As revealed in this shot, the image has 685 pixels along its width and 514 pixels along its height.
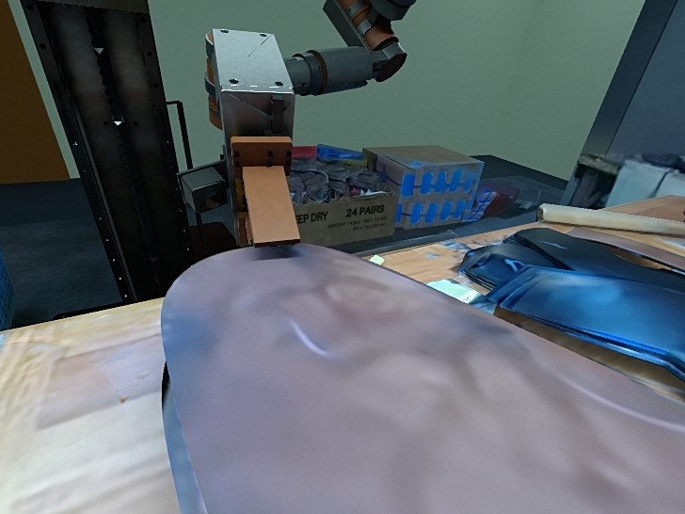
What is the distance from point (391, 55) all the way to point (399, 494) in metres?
0.606

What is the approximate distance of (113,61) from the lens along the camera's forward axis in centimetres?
49.7

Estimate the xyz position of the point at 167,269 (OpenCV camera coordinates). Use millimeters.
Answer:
(-357, 26, 686)

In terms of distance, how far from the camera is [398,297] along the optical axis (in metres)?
0.183

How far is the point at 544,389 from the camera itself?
135 mm

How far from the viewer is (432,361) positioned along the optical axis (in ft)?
0.474

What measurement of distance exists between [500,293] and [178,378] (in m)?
0.243

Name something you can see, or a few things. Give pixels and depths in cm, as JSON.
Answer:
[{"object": "wooden rod", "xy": [629, 221], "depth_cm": 44.0}, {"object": "dark blue leather panel", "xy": [678, 313], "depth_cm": 22.9}]

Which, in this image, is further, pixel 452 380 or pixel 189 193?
pixel 189 193

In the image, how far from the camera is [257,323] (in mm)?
157

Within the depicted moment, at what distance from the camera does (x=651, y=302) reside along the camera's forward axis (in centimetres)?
23.7

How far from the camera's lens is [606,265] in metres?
0.310

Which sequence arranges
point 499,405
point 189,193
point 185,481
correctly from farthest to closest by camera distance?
point 189,193 → point 499,405 → point 185,481

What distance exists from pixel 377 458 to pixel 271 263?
0.410ft

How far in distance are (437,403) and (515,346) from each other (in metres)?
0.055

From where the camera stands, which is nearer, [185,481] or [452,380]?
[185,481]

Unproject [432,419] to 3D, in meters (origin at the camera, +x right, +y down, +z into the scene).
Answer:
(0.033, 0.059, 0.120)

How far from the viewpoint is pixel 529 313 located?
242mm
